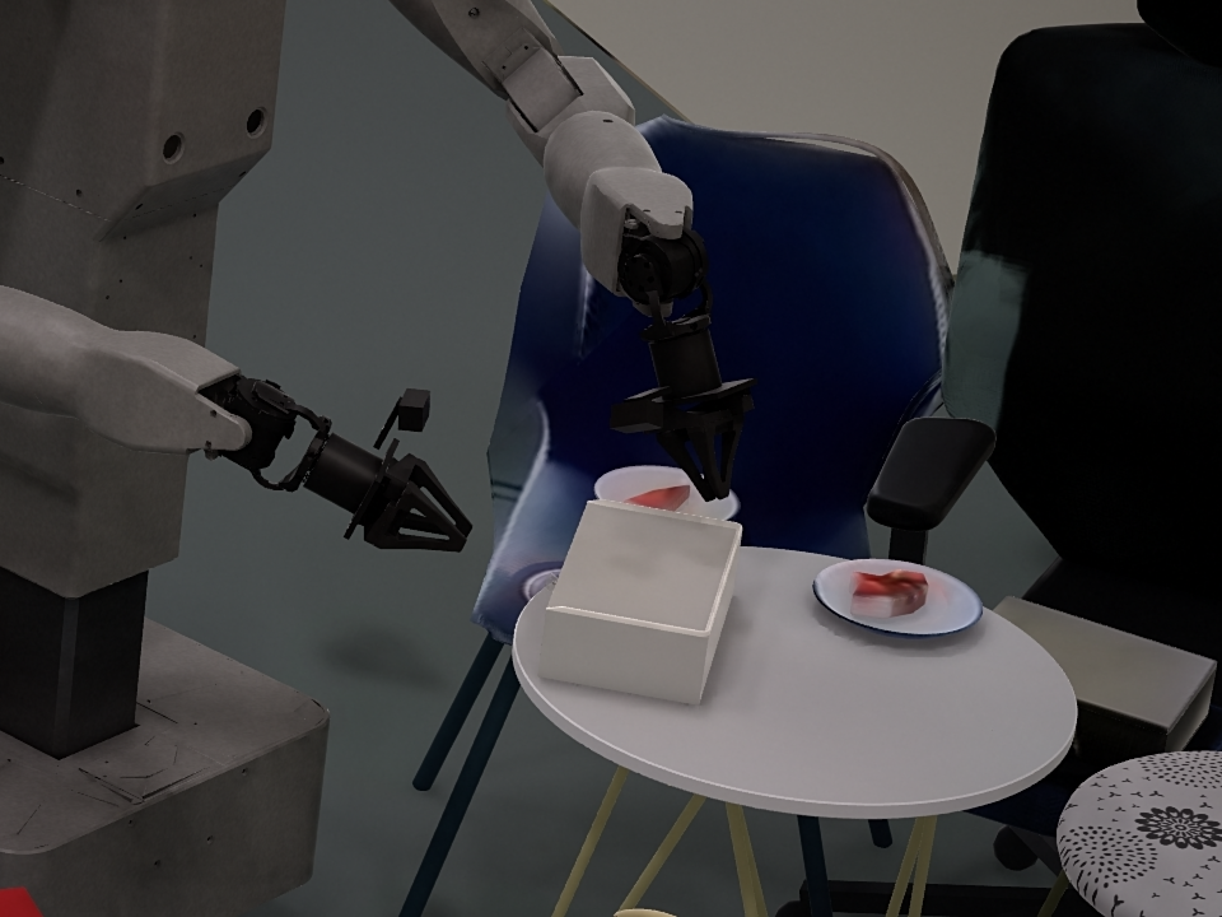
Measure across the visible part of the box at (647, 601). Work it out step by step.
Physical size ~ 16.8 cm
Endpoints: (544, 583), (725, 615)
Size in pixels = sqrt((725 - 544)**2 + (615 - 583)**2) = 184 px
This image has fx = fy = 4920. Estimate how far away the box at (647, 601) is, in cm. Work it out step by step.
Distance = focal length * physical size / size in pixels = 4920 * 16.8 / 184 = 449.2 cm
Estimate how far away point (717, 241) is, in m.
5.33
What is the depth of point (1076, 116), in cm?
512.0
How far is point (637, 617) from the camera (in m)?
4.37
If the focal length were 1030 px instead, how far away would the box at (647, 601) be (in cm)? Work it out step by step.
Distance = focal length * physical size / size in pixels = 1030 * 16.8 / 184 = 94.0 cm
